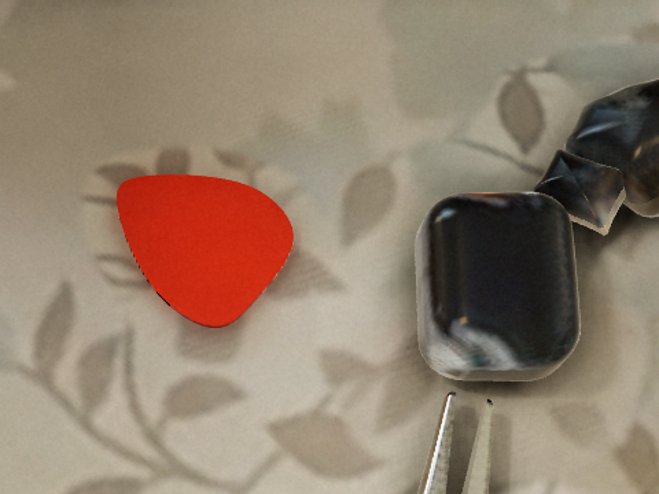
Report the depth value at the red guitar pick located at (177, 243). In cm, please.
23.3 centimetres

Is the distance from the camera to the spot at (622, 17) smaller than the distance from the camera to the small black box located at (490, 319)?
No

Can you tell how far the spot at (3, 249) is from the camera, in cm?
23.2 centimetres

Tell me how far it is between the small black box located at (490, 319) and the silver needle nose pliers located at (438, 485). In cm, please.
2.7 centimetres

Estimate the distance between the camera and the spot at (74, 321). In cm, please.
22.9 centimetres

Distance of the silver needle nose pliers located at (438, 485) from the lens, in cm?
21.5 centimetres

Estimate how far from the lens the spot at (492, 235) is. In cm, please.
22.1 centimetres

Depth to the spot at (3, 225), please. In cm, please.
23.4 centimetres

